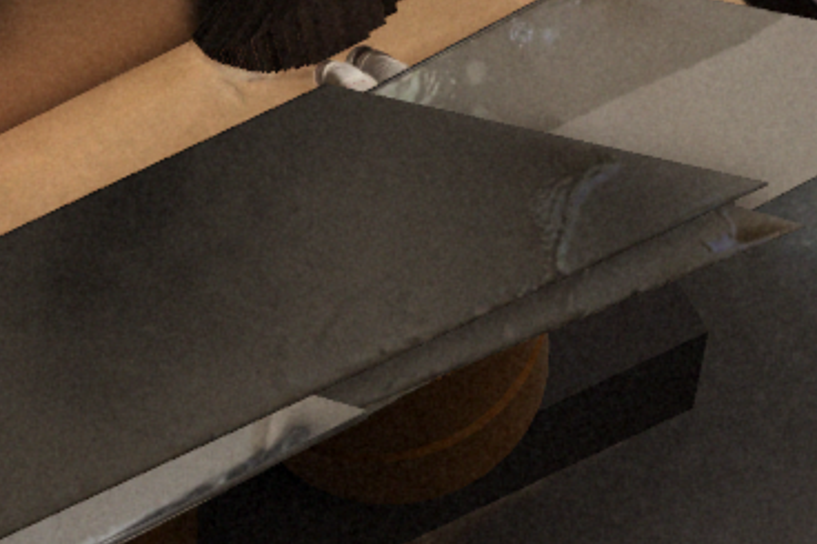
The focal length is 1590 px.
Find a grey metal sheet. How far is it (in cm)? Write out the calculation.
Location: (664, 265)
Endpoints: (323, 397), (767, 215)
Size in pixels = √((767 − 323)² + (397 − 215)²) = 480 px
Physical size ≈ 13.4 cm
Depth = focal length × physical size ÷ size in pixels = 1590 × 13.4 ÷ 480 = 44.4 cm
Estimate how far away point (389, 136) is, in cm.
47.4
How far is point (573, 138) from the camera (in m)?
0.47
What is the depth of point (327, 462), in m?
0.83
